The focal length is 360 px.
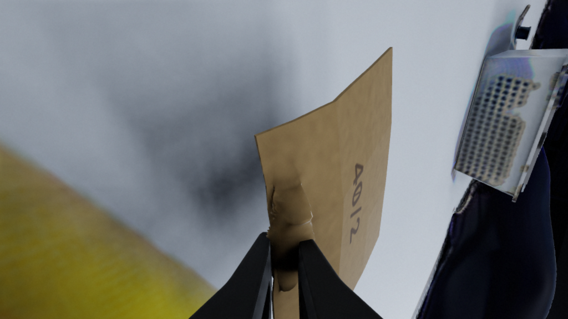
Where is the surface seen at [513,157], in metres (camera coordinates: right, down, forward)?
(0.401, -0.003, 0.625)

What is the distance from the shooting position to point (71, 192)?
0.11 metres

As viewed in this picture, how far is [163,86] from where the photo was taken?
0.12 m

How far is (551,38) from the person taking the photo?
131.7 cm

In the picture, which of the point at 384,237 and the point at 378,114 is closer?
the point at 378,114

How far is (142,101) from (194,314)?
0.07 m

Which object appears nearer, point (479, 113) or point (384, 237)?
point (384, 237)

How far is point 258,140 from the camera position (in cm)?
9.1

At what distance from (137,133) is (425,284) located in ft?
3.13

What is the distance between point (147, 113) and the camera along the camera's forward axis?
11.9 cm

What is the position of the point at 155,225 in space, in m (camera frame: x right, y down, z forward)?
(-0.049, 0.025, 0.137)

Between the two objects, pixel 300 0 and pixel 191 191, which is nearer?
pixel 191 191

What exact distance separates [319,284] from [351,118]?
60 millimetres

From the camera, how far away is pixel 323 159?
4.24 inches

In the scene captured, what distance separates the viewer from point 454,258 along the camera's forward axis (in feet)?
3.09

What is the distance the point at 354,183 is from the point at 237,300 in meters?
0.07

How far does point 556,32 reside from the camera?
1.31 metres

